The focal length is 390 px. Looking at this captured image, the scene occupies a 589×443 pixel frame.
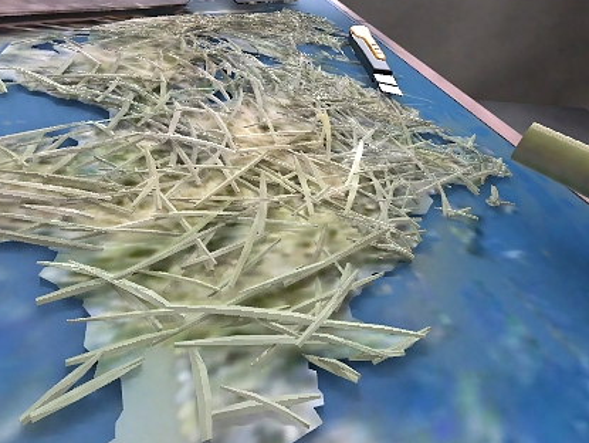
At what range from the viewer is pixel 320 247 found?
0.158 m

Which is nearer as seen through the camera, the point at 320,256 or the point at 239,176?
the point at 320,256

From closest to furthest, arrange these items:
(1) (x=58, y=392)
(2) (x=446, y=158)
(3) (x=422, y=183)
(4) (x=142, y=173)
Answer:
(1) (x=58, y=392)
(4) (x=142, y=173)
(3) (x=422, y=183)
(2) (x=446, y=158)

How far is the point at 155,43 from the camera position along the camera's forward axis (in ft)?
0.921

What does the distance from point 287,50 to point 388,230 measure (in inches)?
8.88

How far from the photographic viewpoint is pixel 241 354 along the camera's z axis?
120 mm

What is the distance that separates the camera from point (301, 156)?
208 mm

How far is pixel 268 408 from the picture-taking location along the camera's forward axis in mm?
109

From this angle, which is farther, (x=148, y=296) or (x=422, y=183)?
(x=422, y=183)

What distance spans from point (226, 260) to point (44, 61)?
0.616ft

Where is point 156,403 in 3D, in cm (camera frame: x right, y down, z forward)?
(-3.5, 4.6, 10.5)

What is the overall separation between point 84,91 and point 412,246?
187 mm

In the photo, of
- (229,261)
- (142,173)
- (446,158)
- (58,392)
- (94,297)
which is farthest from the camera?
(446,158)

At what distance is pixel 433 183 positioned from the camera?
0.210 meters

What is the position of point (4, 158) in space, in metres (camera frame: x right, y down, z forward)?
(-0.120, -0.026, 0.160)

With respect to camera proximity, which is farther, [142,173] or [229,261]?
[142,173]

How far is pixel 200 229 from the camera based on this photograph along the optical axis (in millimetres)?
153

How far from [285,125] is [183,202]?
93 millimetres

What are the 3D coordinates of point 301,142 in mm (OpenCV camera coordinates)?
(4, -45, 219)

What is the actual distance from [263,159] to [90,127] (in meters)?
0.086

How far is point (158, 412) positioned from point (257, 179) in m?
0.104

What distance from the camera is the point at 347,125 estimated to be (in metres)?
0.240

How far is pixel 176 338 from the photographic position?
0.390 ft
